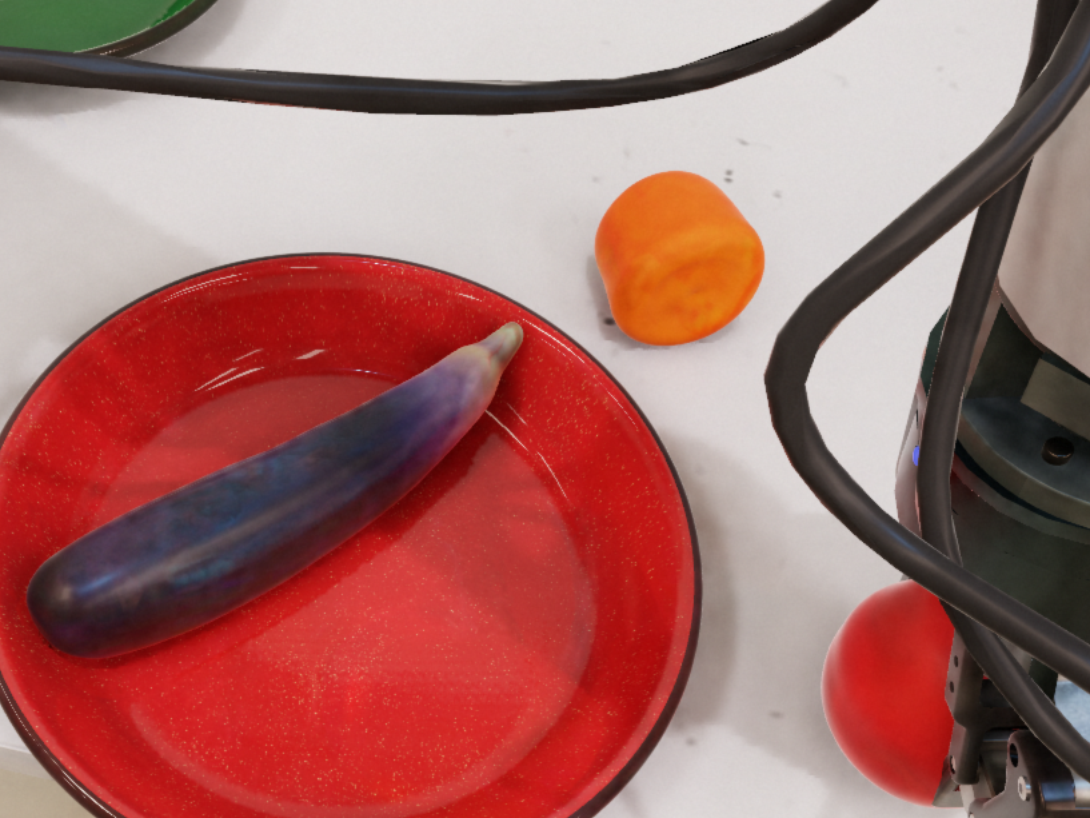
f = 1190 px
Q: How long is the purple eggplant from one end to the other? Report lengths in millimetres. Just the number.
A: 178
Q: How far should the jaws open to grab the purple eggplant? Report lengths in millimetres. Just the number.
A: 43
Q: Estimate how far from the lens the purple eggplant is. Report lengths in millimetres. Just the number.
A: 377
